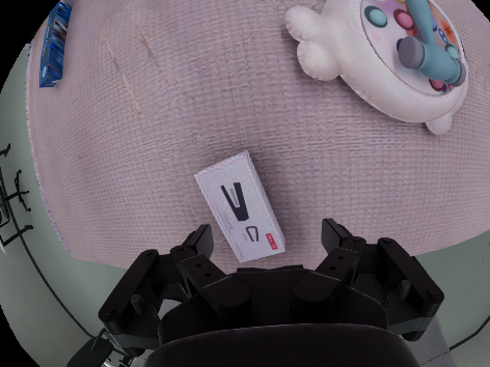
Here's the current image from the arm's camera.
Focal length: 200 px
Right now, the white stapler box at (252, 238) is 8.3 cm from the gripper tips.
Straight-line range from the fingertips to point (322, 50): 16.7 cm.
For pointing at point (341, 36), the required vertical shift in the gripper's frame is up.
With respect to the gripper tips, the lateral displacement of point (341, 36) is 6.9 cm right.
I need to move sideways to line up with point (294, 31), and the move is 2.7 cm right.
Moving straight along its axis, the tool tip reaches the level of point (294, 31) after 3.1 cm.
